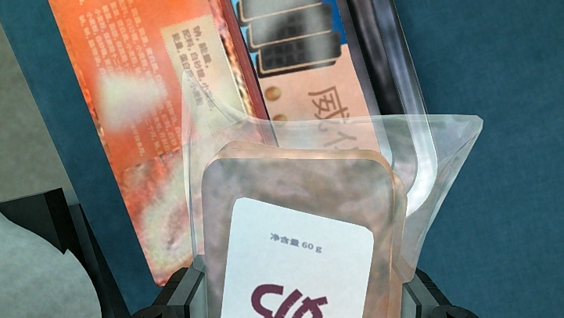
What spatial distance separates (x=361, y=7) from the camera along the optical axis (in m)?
0.208

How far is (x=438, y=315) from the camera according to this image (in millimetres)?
94

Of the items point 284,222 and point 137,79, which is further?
point 137,79

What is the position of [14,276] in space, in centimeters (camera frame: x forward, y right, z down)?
(23.4, -17.5, 7.7)

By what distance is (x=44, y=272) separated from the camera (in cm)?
24.7

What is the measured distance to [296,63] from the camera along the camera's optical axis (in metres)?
0.181

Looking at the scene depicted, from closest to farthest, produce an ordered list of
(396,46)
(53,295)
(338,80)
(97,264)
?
(338,80) < (396,46) < (53,295) < (97,264)

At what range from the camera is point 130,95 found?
18.7 centimetres

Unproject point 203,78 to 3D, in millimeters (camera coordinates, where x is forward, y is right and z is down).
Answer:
(183, -40, -41)

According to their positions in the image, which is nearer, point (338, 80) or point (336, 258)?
point (336, 258)

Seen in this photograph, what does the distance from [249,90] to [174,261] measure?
0.103m

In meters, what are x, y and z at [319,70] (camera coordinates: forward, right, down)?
(0.180, 0.019, -0.045)

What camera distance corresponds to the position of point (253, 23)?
0.594 feet

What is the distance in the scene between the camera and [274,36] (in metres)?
0.181

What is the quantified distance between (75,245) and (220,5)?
0.216 m

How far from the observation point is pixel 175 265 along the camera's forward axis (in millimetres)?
198

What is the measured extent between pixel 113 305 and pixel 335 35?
26.6 cm

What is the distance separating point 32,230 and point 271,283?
0.773 feet

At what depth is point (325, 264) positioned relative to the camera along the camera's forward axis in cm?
10.9

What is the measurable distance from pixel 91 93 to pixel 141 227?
0.252 ft

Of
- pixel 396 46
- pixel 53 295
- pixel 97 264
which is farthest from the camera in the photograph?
pixel 97 264

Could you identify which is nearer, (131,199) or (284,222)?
(284,222)

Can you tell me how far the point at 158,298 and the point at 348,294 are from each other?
0.060 metres
